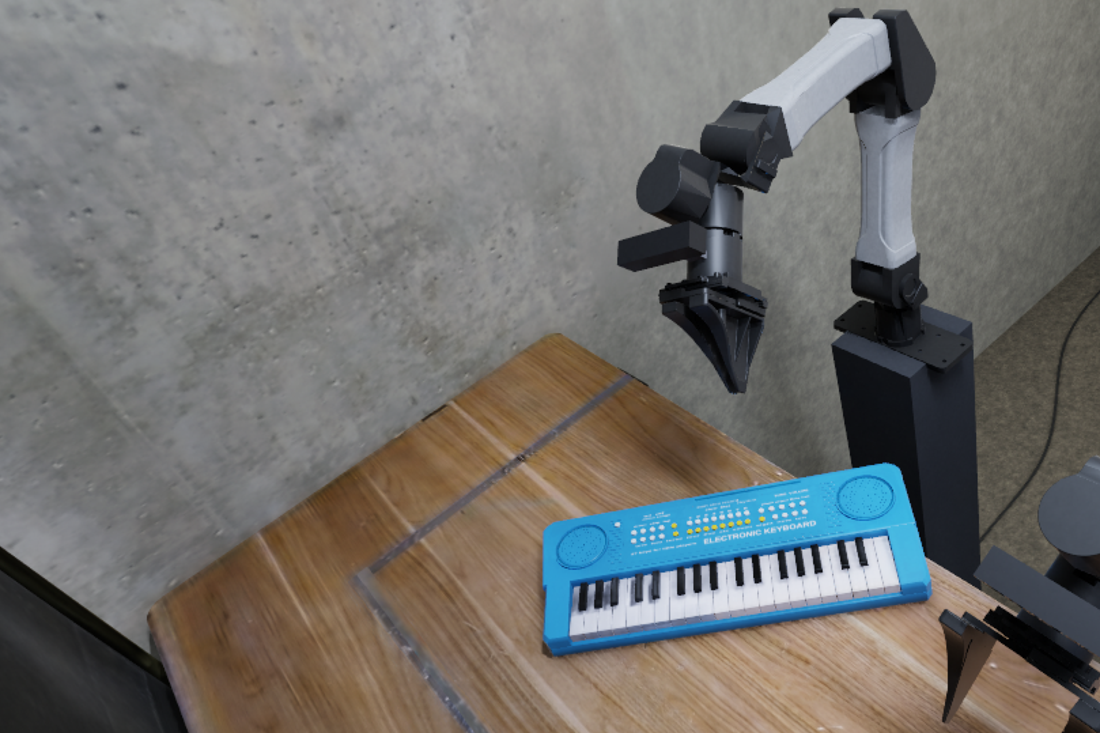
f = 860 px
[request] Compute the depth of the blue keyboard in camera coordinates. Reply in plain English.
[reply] From the lens, the blue keyboard is about 962 mm away.
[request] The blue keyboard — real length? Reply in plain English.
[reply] Judging from the image, the blue keyboard is about 426 mm long.
